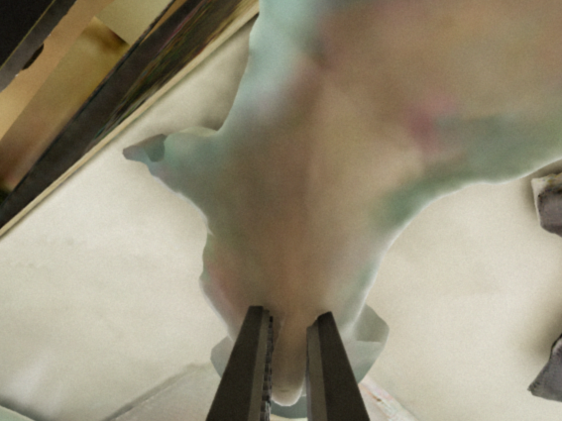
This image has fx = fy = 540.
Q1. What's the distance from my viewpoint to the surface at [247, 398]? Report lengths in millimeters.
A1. 115 mm

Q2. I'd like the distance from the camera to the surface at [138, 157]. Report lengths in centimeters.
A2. 17.7 cm

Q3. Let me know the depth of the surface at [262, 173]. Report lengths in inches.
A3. 6.3 in

